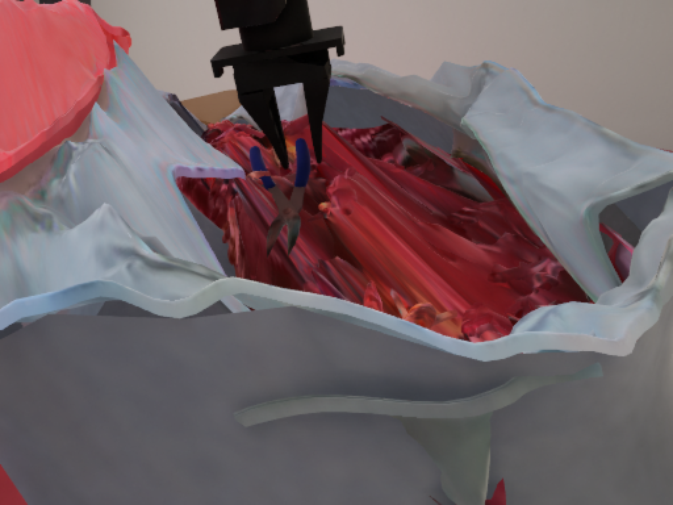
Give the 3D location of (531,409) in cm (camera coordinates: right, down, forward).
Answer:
(7.7, 6.2, 31.6)

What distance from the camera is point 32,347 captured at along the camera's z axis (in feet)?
0.98

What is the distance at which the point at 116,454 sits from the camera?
305 mm

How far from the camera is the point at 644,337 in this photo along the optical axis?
34.6cm

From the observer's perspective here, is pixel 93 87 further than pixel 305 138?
No

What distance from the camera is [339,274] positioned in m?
0.60

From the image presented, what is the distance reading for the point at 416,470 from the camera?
1.040 ft

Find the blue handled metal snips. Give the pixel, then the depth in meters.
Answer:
(292, 220), 0.616 meters

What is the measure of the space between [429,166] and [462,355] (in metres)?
0.54

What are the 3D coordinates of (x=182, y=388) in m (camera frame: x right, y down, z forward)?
(-0.059, 0.052, 0.306)

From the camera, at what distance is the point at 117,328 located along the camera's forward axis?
0.30 metres

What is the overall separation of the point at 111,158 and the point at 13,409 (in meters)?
0.21

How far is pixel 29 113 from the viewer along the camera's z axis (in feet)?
1.72

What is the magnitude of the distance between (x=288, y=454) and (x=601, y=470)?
144mm

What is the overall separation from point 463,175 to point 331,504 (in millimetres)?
527

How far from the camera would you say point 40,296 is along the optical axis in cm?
29.6

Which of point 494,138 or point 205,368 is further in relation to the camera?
point 494,138

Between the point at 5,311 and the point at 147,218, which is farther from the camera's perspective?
the point at 147,218
